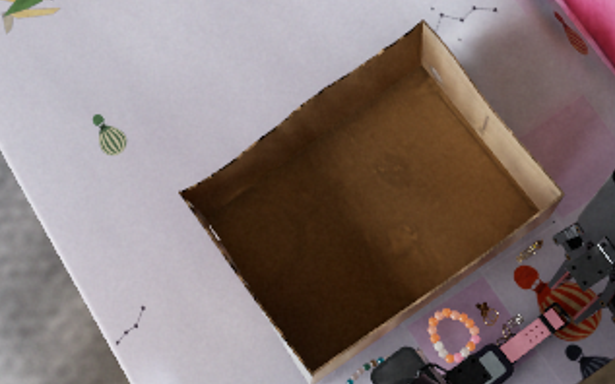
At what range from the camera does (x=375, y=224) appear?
1282 millimetres

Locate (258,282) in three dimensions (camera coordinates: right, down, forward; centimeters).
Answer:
(-5.1, 9.5, 127.5)

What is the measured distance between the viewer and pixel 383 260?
50.09 inches

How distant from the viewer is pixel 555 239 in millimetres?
1140

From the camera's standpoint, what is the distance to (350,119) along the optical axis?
1310 mm

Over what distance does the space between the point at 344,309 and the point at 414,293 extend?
2.93 inches

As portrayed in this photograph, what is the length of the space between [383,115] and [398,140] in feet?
0.108

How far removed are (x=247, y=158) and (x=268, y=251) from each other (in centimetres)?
12.2

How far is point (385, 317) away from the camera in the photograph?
49.55 inches

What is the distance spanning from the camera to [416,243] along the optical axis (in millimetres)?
1274

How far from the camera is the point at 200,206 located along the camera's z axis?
1.252 meters

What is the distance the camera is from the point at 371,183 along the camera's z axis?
4.240ft

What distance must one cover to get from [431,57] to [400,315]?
0.288 m

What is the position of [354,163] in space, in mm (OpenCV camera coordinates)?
(50, -30, 1298)
